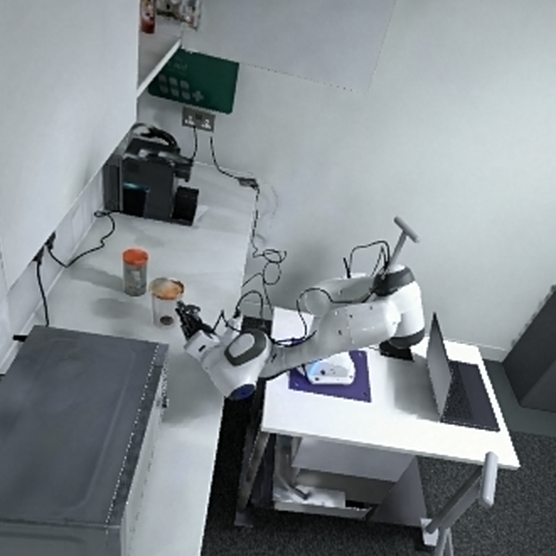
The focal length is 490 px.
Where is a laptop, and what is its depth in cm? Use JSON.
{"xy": [475, 411], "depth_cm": 179.0}
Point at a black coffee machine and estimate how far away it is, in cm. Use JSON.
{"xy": [154, 179], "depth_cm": 178.8}
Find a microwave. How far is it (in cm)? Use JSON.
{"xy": [39, 442], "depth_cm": 85.6}
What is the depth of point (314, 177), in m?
2.42
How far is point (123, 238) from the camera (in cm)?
177.2
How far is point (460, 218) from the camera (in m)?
2.58
